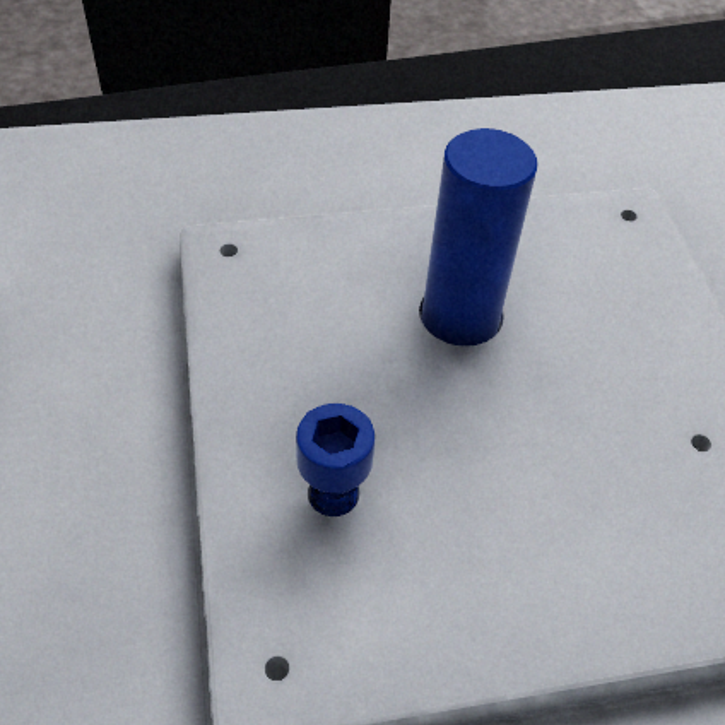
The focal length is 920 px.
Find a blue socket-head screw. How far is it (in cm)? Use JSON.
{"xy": [337, 442], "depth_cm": 15.0}
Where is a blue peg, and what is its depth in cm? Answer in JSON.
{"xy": [464, 214], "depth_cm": 15.8}
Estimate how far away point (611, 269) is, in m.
0.20
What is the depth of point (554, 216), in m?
0.21
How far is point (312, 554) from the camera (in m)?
0.15
